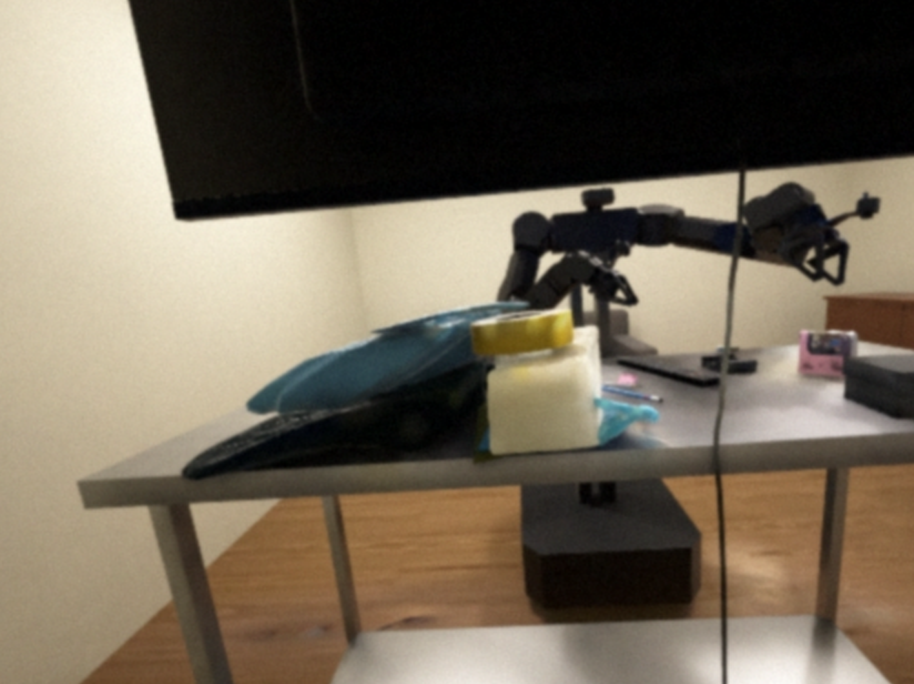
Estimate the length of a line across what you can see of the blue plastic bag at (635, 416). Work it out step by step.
Actual size ≈ 6.2 cm
Edge pixels: (602, 420), (658, 415)
Size in the image = √((658 - 602)² + (420 - 415)²) = 56 px
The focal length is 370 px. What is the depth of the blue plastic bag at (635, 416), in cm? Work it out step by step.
Depth = focal length × actual size / size in the image = 370 × 6.2 / 56 = 41.0 cm
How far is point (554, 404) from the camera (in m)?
0.423
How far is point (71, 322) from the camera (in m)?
1.190
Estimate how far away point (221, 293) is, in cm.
179.8
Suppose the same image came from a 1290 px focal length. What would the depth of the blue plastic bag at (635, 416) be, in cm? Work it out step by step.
Depth = focal length × actual size / size in the image = 1290 × 6.2 / 56 = 142.8 cm
